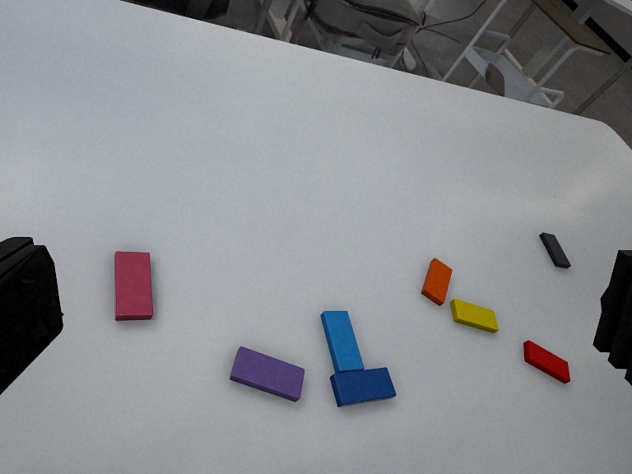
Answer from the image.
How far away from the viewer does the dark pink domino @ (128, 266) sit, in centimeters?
26.9 centimeters

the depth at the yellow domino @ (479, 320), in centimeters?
37.9 centimeters

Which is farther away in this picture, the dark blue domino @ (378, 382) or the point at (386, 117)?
The point at (386, 117)

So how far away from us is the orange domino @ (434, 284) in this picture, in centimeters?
38.0 centimeters

